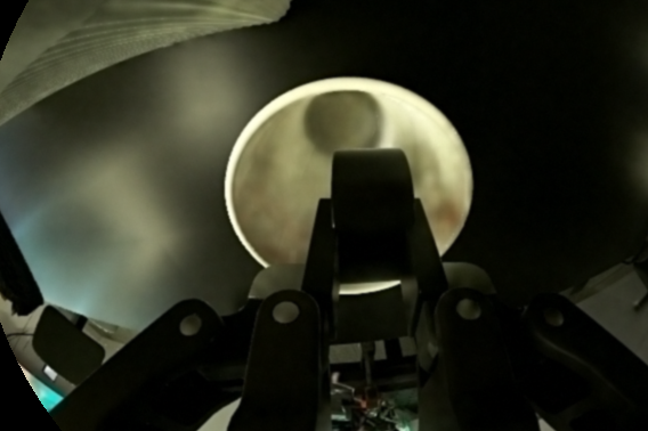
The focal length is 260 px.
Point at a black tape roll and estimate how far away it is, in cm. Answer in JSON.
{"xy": [358, 213], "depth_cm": 6.9}
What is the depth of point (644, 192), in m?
0.243
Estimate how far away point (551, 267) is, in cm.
29.0
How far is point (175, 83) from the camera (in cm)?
14.8
